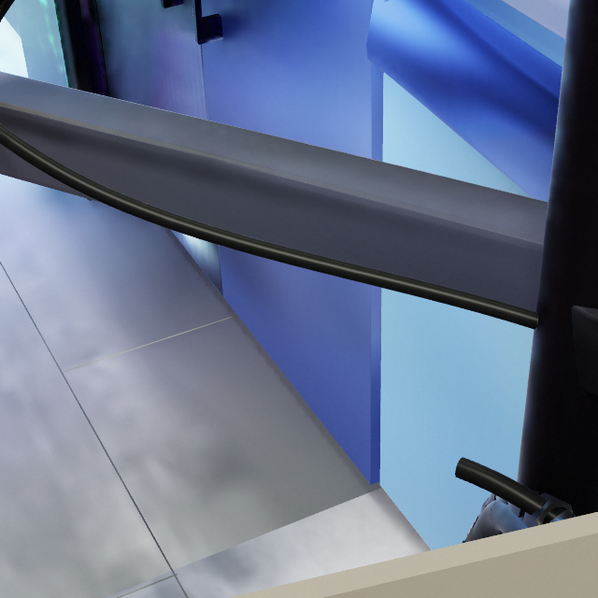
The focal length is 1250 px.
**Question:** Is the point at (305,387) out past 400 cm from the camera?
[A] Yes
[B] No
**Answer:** B

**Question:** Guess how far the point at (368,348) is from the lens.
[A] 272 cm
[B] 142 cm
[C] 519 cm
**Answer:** B

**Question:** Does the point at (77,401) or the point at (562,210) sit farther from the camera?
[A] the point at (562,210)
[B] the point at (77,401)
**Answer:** B

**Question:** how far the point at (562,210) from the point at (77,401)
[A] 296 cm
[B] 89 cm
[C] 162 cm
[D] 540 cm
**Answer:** C

